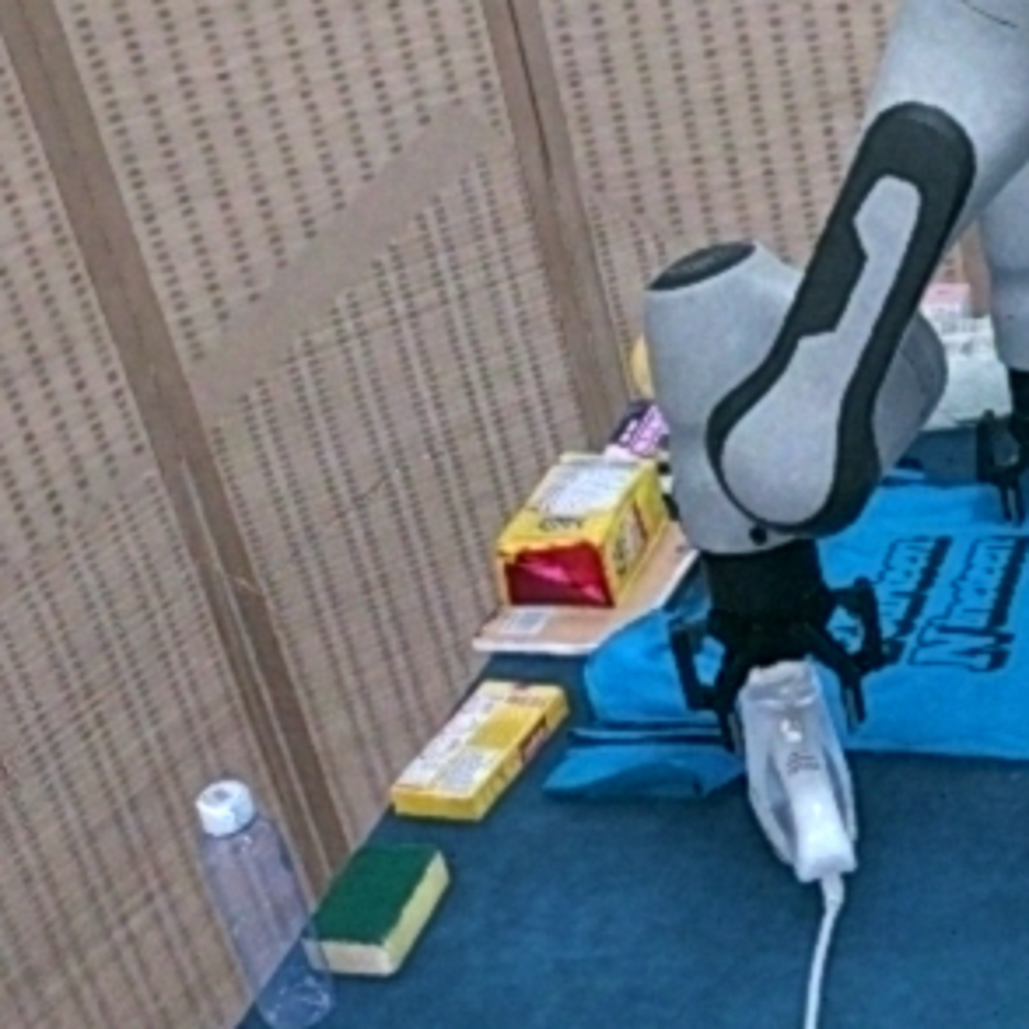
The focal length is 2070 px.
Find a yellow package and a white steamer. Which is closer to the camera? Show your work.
Yellow package: pixel (607, 530), depth ≈ 175.5 cm
White steamer: pixel (778, 757), depth ≈ 138.5 cm
Compare the depths: 138.5 < 175.5
Closer to the camera: white steamer
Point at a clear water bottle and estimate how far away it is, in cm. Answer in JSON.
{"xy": [236, 873], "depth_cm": 129.6}
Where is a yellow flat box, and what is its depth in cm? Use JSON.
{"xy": [481, 743], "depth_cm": 159.3}
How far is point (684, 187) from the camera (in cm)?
243.7
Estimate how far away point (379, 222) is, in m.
2.32
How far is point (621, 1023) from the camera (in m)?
1.31
